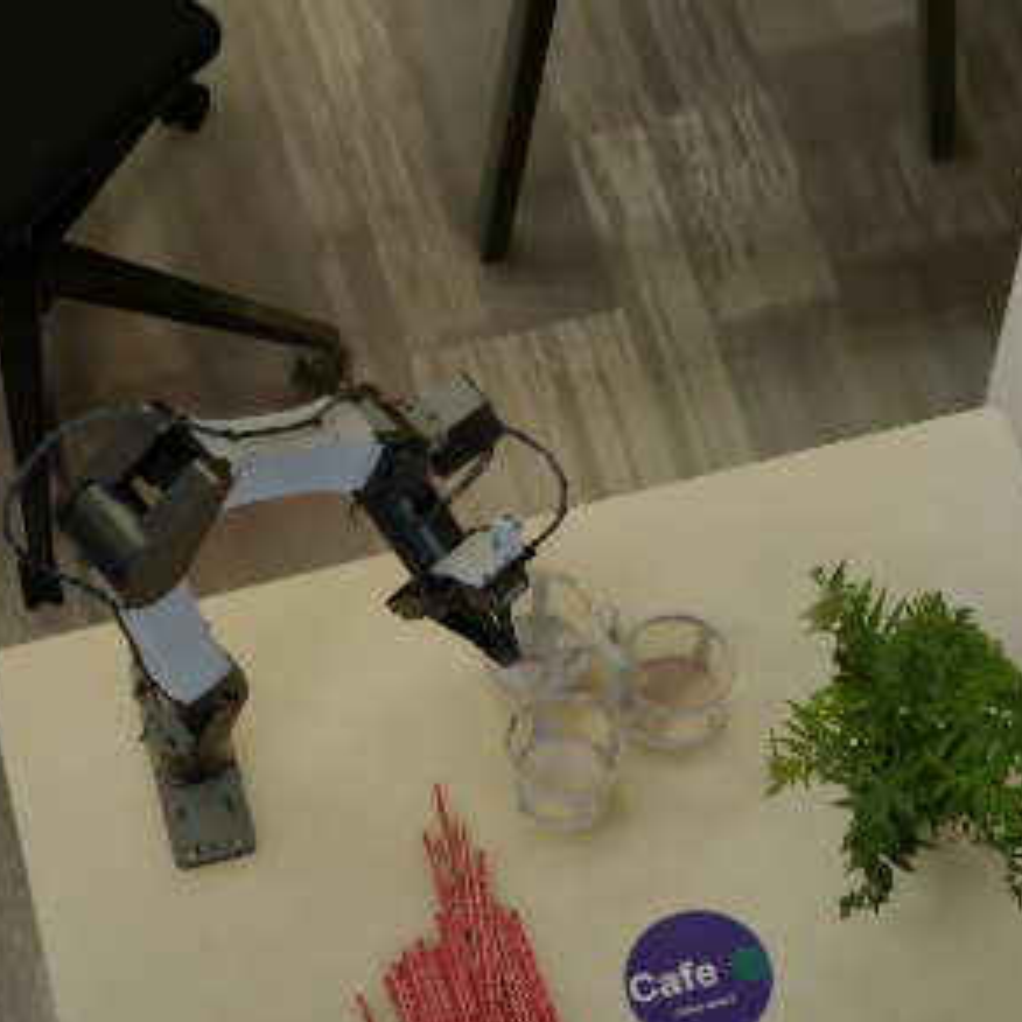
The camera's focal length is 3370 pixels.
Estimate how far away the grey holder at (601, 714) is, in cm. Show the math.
Real size ~ 18.0 cm
Edge pixels: (490, 679), (696, 744)
Size in pixels = sqrt((696 - 490)**2 + (744 - 679)**2) = 216 px
Distance = focal length * real size / size in pixels = 3370 * 18.0 / 216 = 280.8 cm
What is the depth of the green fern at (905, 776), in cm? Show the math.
Real size ~ 24.8 cm
Edge pixels: (855, 906), (970, 609)
Size in pixels = sqrt((970 - 855)**2 + (906 - 609)**2) = 318 px
Distance = focal length * real size / size in pixels = 3370 * 24.8 / 318 = 262.8 cm
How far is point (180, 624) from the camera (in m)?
2.585
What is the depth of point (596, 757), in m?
2.768
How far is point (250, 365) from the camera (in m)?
3.822
